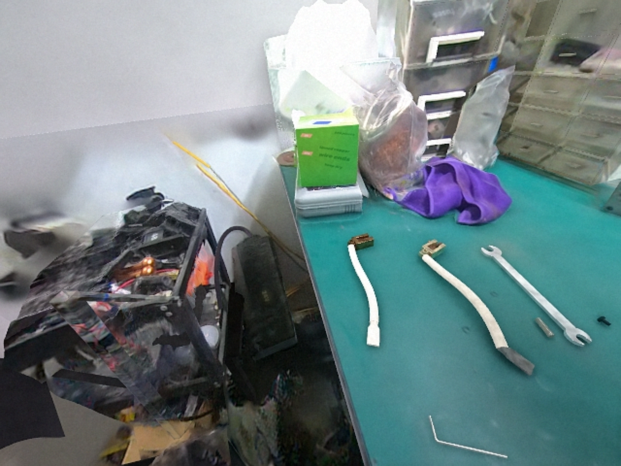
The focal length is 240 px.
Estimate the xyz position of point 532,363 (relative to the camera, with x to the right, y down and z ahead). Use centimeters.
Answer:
(19.2, 11.3, 20.7)

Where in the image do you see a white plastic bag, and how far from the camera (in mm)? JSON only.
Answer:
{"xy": [307, 37], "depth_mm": 457}

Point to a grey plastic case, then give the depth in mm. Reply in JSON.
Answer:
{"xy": [309, 209], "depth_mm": 398}

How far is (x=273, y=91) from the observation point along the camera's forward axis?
582 millimetres

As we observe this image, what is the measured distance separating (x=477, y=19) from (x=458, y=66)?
6.7cm

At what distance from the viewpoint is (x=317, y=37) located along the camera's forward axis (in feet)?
1.497

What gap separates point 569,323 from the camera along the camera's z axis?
0.757ft

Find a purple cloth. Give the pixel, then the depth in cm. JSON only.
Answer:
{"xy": [486, 203], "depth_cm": 38.3}

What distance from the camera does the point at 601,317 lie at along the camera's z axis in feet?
0.758

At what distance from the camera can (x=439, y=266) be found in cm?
29.2

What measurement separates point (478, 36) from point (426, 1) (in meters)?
0.111

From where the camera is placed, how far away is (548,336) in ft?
0.738

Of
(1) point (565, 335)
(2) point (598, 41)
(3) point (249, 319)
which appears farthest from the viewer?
(3) point (249, 319)

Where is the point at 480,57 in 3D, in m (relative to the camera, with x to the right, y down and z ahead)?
(0.319, -0.328, 0.447)

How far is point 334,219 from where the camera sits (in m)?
0.408

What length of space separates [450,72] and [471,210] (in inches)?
11.36

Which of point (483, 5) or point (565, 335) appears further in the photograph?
point (483, 5)

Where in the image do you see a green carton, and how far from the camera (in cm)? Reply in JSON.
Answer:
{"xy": [334, 164], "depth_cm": 40.1}

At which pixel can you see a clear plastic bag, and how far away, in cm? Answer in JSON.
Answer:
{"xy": [484, 131], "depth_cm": 48.0}

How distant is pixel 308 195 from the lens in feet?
1.306

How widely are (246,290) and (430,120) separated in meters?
0.724
